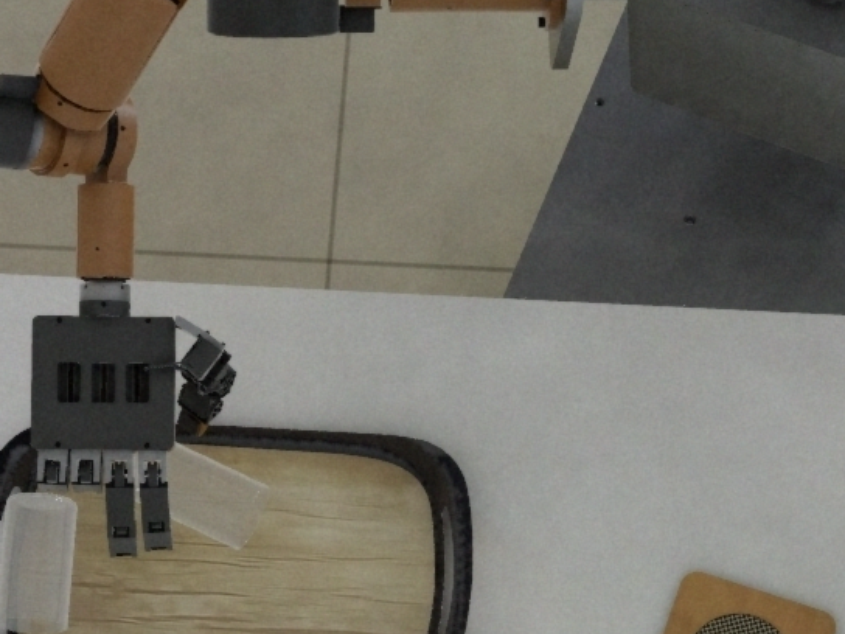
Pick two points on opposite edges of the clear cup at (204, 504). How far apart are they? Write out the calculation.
Physical size ≈ 6.3 cm
Opposite edges: (194, 528), (223, 466)
Size in pixels = √((223 − 194)² + (528 − 466)²) = 68 px
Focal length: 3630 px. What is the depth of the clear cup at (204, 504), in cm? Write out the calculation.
Distance = focal length × physical size ÷ size in pixels = 3630 × 6.3 ÷ 68 = 336.3 cm
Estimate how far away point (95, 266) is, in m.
3.190
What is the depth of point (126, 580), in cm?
336.6
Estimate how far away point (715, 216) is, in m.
3.831
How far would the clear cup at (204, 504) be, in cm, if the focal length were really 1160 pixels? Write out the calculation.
Distance = focal length × physical size ÷ size in pixels = 1160 × 6.3 ÷ 68 = 107.5 cm
